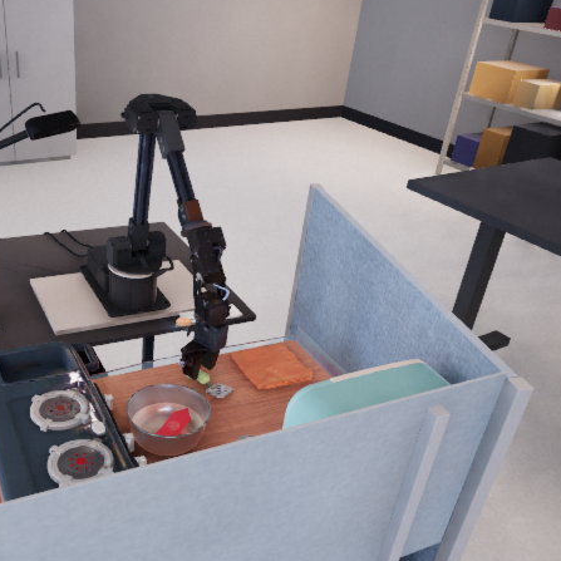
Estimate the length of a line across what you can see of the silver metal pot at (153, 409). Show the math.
Real size ≈ 11.5 cm
Opposite edges: (129, 419), (209, 419)
Size in pixels = 209 - 129 = 80 px
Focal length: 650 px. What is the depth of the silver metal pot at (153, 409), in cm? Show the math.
Depth = focal length × real size / size in pixels = 650 × 11.5 / 80 = 93.4 cm
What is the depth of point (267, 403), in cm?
101.7
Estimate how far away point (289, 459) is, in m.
0.681
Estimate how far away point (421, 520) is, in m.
0.876
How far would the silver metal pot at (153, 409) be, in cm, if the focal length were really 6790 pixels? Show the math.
Depth = focal length × real size / size in pixels = 6790 × 11.5 / 80 = 976.1 cm
